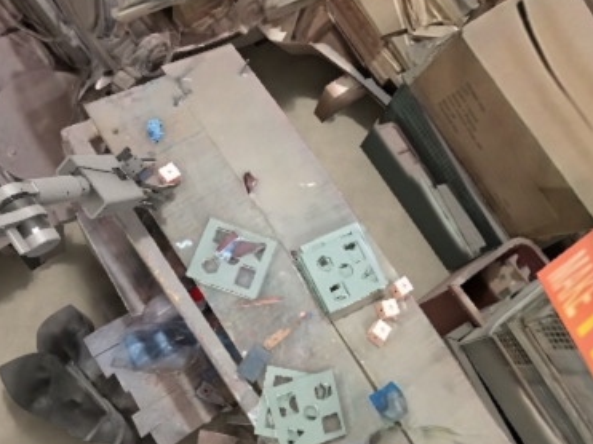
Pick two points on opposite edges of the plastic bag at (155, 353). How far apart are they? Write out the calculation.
True span ≈ 11.4 cm
Endpoints: (155, 323), (155, 373)
Apparent span = 373 - 323 = 50 px
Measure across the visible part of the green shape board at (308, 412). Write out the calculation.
True span ≈ 12.3 cm
Endpoints: (273, 421), (340, 404)
Apparent span = √((340 - 273)² + (421 - 404)²) = 69 px
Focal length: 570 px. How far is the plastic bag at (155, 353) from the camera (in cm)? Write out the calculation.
Distance from the camera = focal length × true span / apparent span = 570 × 11.4 / 50 = 130.0 cm
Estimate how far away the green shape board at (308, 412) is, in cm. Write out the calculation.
Distance from the camera = focal length × true span / apparent span = 570 × 12.3 / 69 = 101.6 cm
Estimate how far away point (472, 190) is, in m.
1.604
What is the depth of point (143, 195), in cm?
94.8
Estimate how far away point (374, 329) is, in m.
1.080
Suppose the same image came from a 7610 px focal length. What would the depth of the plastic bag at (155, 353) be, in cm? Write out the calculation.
Distance from the camera = focal length × true span / apparent span = 7610 × 11.4 / 50 = 1735.1 cm
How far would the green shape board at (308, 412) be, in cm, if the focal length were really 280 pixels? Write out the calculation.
Distance from the camera = focal length × true span / apparent span = 280 × 12.3 / 69 = 49.9 cm
